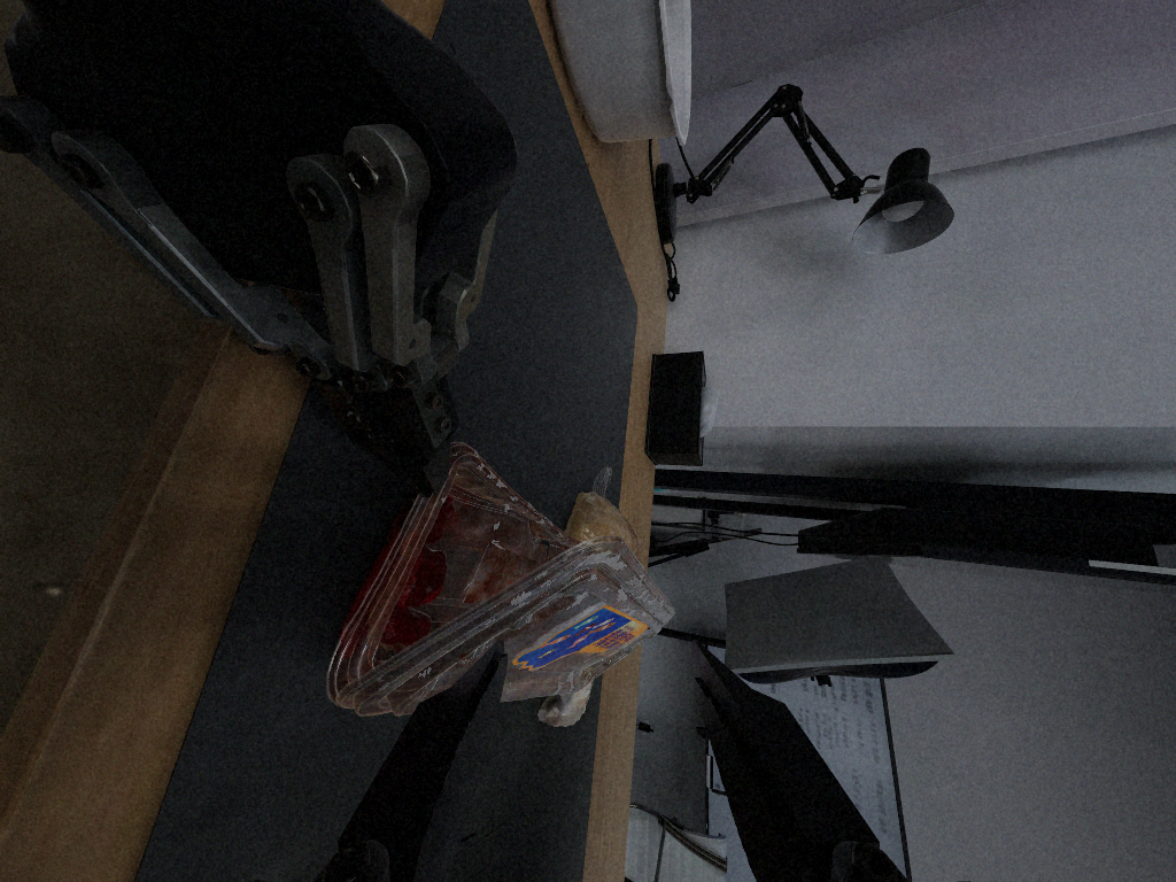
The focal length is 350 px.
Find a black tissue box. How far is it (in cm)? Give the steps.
Pixel: (677, 430)
Edges: (678, 465), (687, 352)
Size in pixels = √((687 − 678)² + (465 − 352)²) = 113 px
Real size ≈ 21.5 cm
Distance from the camera = focal length × real size ÷ size in pixels = 350 × 21.5 ÷ 113 = 66.6 cm
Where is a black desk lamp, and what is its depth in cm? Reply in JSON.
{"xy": [664, 193], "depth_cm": 67.4}
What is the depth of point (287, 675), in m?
0.118
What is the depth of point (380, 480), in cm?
14.8
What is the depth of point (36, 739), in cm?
7.9
